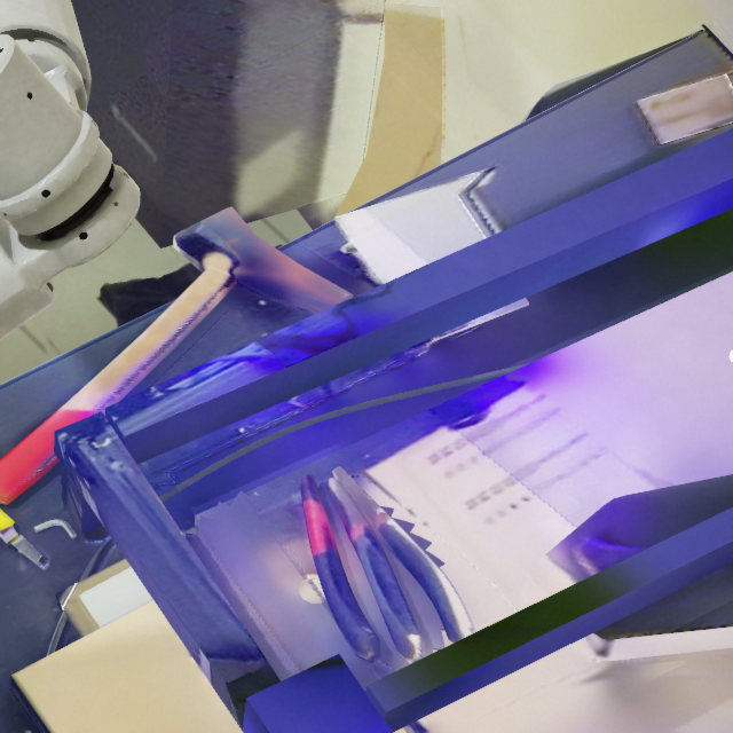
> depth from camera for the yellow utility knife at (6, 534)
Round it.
1.6 meters
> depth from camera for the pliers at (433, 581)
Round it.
1.6 meters
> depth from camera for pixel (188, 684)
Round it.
1.6 meters
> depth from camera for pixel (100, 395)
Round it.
1.7 meters
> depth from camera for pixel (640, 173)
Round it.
1.8 meters
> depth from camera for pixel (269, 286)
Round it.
1.8 meters
